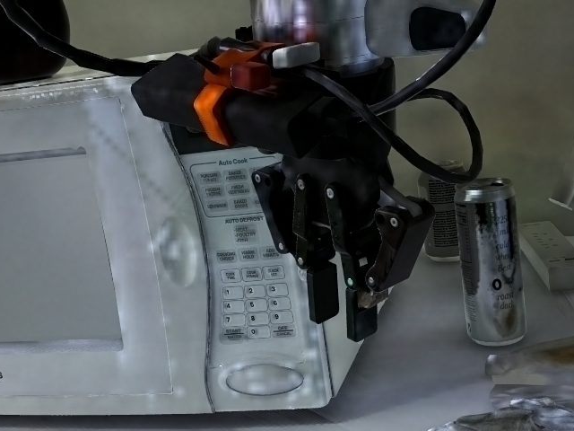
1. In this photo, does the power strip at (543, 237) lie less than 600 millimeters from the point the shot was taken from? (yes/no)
no
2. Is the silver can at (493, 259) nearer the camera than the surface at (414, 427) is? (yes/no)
no
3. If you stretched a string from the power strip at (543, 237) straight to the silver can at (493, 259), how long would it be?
293 millimeters
